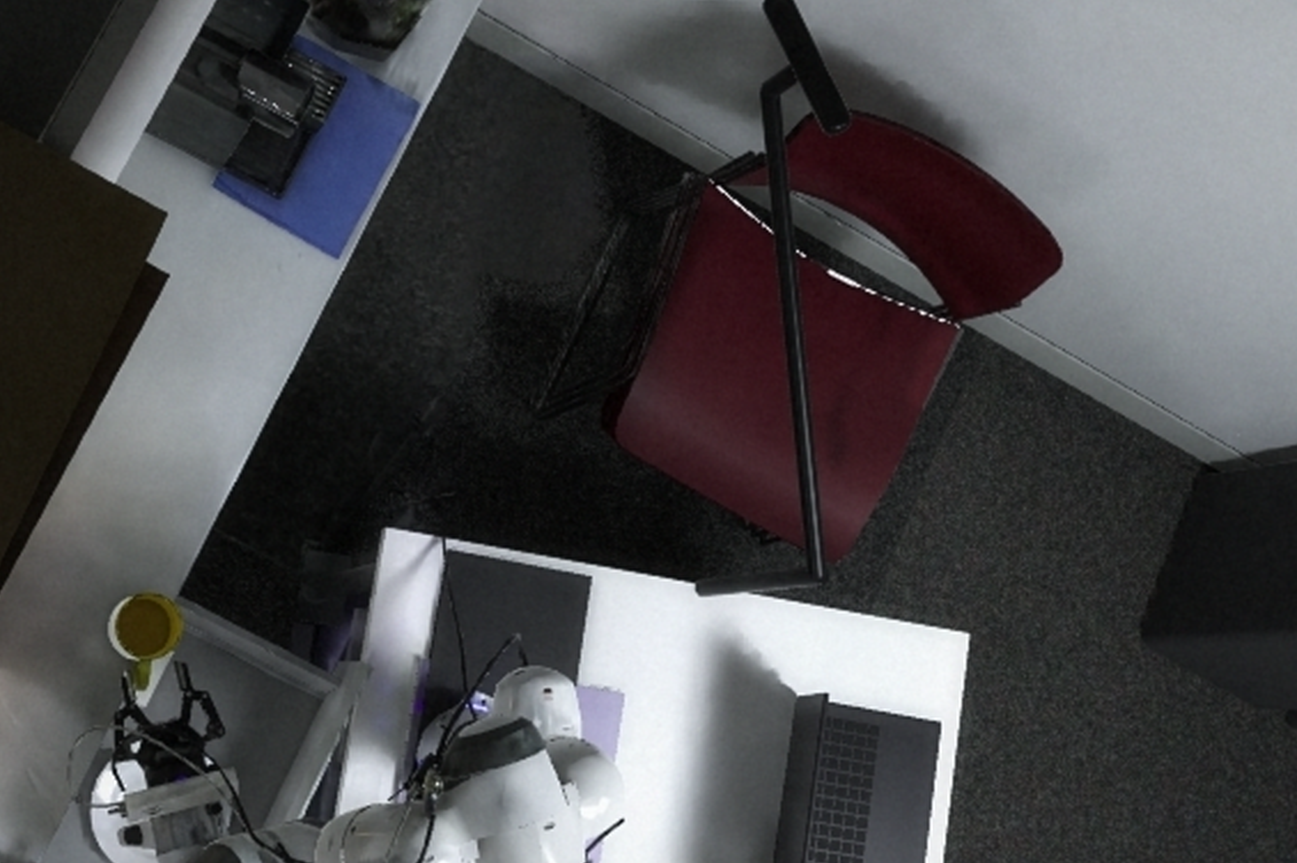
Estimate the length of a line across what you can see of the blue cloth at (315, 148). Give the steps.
True size ≈ 24.7 cm
Edge pixels: (273, 224), (360, 70)
Size in the image = √((360 - 273)² + (224 - 70)²) = 177 px
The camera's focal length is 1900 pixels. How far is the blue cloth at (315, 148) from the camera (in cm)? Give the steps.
Distance from the camera = focal length · true size / size in the image = 1900 · 24.7 / 177 = 265.1 cm
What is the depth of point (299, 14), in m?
2.321
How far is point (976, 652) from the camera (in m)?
3.679
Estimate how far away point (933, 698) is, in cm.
280.5
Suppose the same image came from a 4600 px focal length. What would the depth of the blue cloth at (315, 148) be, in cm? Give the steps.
Distance from the camera = focal length · true size / size in the image = 4600 · 24.7 / 177 = 641.9 cm
